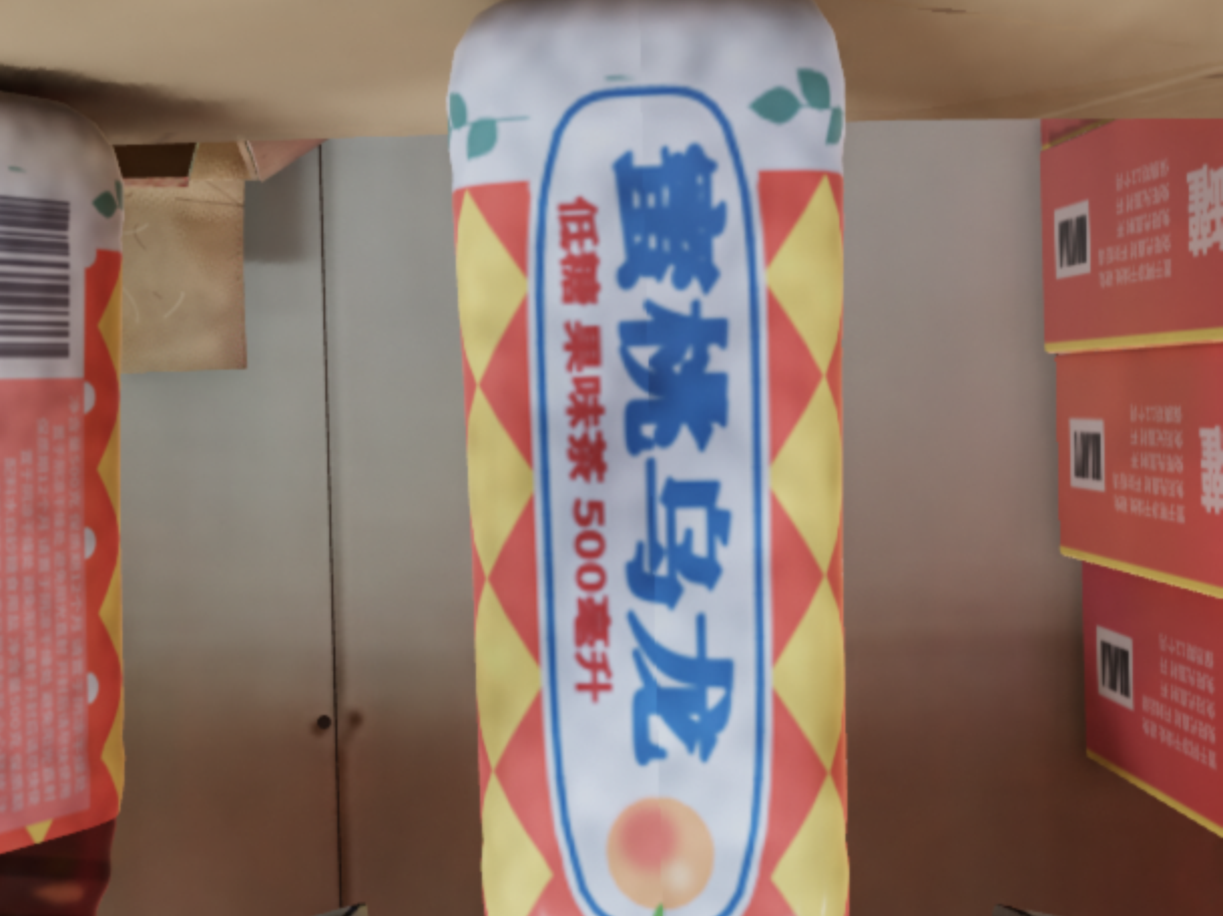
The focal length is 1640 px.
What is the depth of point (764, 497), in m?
0.227
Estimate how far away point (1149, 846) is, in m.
0.814
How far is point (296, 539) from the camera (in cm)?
82.3
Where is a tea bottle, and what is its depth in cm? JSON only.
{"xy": [717, 712], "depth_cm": 22.8}
